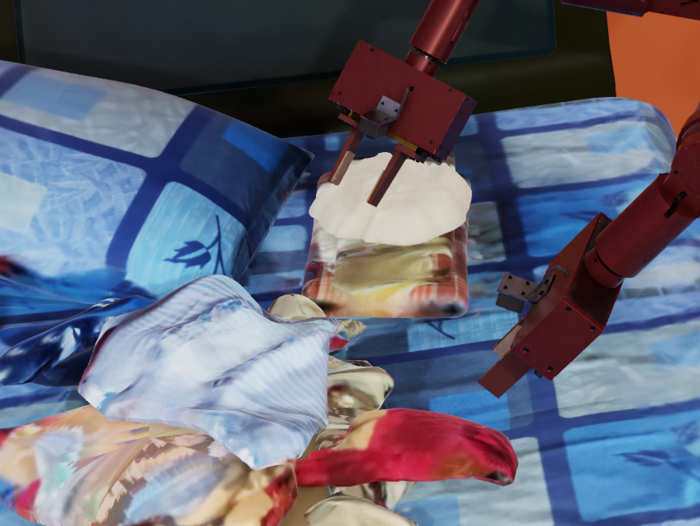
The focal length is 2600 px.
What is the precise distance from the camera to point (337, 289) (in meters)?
2.912

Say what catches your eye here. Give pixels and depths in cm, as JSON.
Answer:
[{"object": "striped shirt", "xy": [214, 378], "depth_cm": 256.4}, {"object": "red cloth", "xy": [401, 441], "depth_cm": 252.3}]

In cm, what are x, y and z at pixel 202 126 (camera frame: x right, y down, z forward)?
(-18.3, -17.0, 322.3)

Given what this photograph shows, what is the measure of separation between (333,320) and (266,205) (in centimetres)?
40.9

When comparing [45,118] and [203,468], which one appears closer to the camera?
[203,468]

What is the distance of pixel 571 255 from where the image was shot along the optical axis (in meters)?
2.224

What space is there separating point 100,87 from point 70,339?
62.9 cm

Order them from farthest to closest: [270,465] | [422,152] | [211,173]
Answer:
[211,173] > [422,152] > [270,465]

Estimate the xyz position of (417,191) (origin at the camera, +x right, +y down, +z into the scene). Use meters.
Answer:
(0.078, -0.083, 3.012)

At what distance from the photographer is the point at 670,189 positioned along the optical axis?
211.6cm

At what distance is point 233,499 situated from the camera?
97.34 inches

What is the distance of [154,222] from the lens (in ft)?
10.105

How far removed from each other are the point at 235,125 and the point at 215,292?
1.890 feet

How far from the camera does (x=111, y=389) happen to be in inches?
102.59

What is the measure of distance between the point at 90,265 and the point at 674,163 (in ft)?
3.651

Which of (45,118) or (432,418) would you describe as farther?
(45,118)

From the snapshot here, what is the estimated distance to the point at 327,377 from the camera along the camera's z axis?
8.809ft

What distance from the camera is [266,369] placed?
8.430ft
